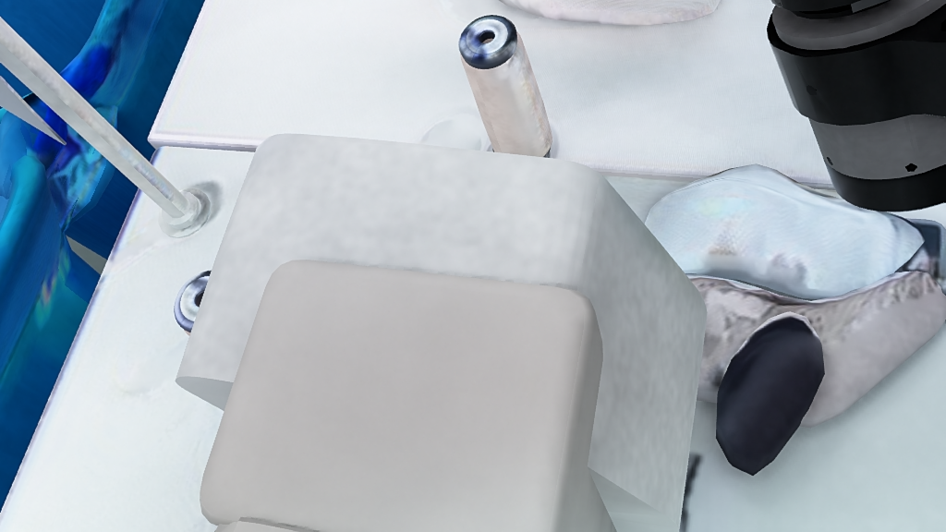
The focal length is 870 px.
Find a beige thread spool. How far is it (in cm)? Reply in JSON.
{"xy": [515, 94], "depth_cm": 48.9}
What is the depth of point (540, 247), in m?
0.291
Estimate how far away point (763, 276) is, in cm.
47.2
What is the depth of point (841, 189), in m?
0.321
